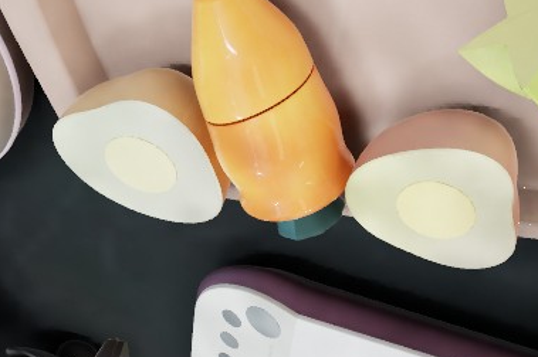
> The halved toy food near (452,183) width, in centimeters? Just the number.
4.9
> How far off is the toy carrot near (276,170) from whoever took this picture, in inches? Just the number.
10.9
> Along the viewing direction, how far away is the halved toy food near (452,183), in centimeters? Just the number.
27.3
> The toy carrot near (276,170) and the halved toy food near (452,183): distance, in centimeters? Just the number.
4.9
